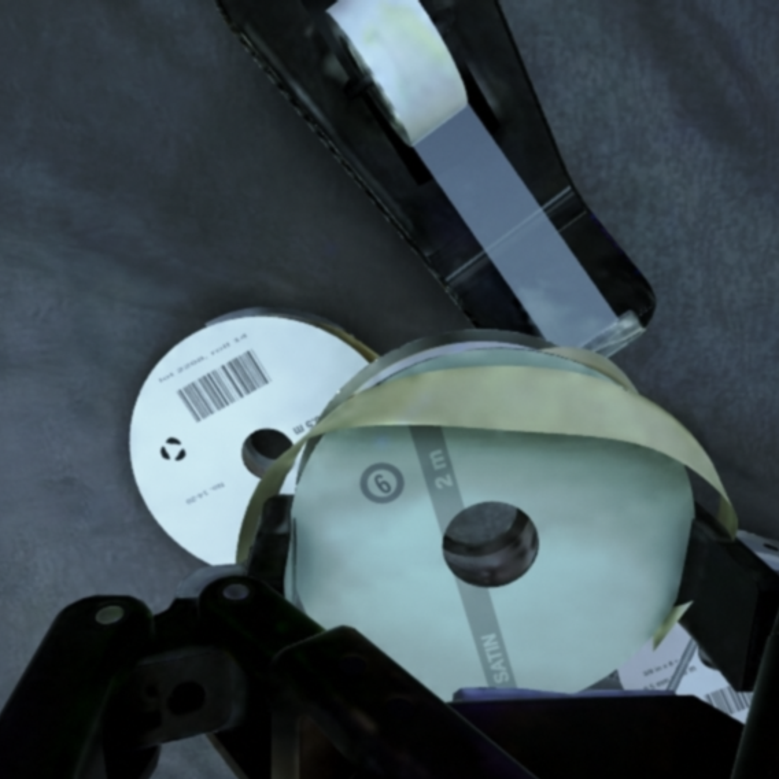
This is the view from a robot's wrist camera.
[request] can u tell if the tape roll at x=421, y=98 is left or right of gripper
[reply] left
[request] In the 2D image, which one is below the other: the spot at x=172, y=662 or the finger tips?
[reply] the spot at x=172, y=662
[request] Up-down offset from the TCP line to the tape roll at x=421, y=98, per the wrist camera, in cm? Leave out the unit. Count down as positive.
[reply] -9.7
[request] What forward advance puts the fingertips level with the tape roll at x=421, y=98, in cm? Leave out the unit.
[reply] 4.1
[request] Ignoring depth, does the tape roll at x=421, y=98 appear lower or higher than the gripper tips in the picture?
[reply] higher
